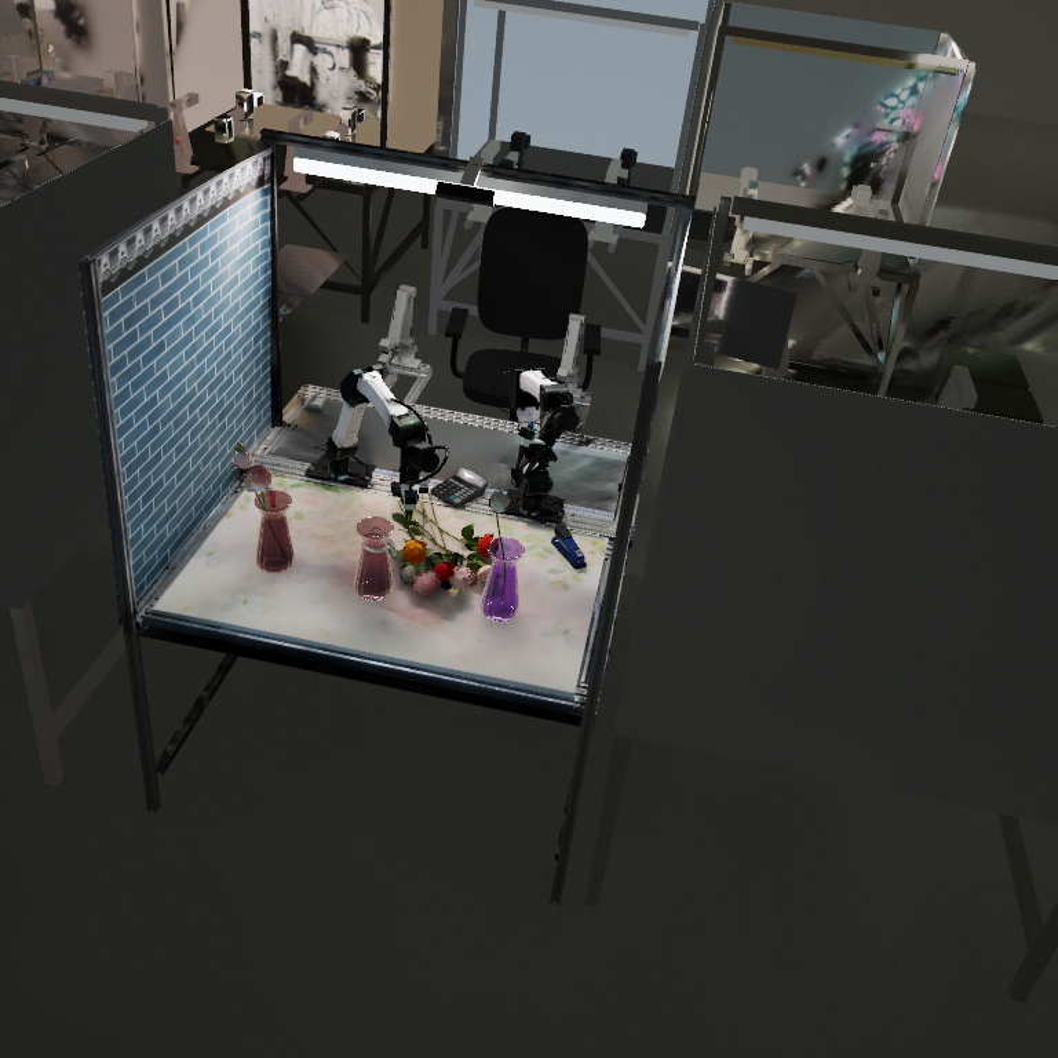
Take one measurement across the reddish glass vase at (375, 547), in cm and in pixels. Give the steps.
Actual size ≈ 22.5 cm
Edge pixels: (373, 600), (377, 516)
Apparent size = √((377 − 373)² + (600 − 516)²) = 84 px
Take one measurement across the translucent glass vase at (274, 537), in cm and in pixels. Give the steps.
Actual size ≈ 22.9 cm
Edge pixels: (274, 490), (274, 574)
Apparent size = 574 − 490 = 84 px
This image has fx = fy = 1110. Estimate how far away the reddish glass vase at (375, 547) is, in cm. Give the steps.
Distance from the camera = focal length × actual size / apparent size = 1110 × 22.5 / 84 = 297.3 cm
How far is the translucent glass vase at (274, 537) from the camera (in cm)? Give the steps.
Distance from the camera = focal length × actual size / apparent size = 1110 × 22.9 / 84 = 302.6 cm
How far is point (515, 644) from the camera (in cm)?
288.8
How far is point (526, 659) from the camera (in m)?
2.843
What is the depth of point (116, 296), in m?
2.508
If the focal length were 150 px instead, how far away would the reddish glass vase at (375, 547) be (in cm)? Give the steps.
Distance from the camera = focal length × actual size / apparent size = 150 × 22.5 / 84 = 40.2 cm
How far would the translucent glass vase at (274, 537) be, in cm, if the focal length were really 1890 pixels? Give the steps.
Distance from the camera = focal length × actual size / apparent size = 1890 × 22.9 / 84 = 515.2 cm
